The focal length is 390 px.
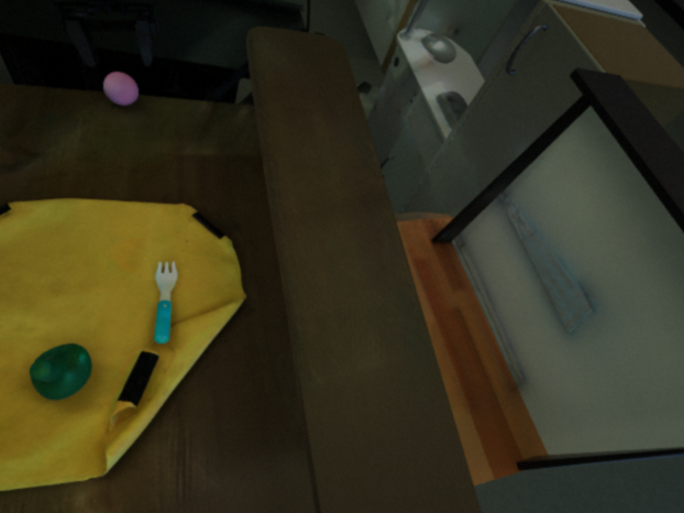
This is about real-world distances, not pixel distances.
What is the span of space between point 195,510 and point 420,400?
221 mm

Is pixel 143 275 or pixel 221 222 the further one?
pixel 221 222

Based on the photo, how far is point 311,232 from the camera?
1.225 feet

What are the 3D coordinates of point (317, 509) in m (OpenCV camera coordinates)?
(-0.017, 0.171, 0.268)

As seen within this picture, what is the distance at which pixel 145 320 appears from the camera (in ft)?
1.344

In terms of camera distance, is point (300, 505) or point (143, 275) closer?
point (300, 505)

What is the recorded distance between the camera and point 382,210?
1.359 feet

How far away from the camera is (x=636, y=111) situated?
0.449m

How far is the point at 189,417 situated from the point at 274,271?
7.29 inches

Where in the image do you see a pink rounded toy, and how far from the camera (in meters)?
[114,85], 0.515 meters

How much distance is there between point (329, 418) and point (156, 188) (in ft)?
1.205

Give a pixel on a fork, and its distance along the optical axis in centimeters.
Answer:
[164,324], 39.6 centimeters

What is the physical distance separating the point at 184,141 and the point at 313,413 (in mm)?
426

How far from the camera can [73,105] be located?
523mm

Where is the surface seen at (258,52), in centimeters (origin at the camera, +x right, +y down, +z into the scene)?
(-10.4, -25.5, 48.9)

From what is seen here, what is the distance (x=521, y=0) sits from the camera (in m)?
1.243

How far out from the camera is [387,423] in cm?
30.4

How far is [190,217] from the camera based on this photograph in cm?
47.4

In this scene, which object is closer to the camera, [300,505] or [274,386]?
[300,505]
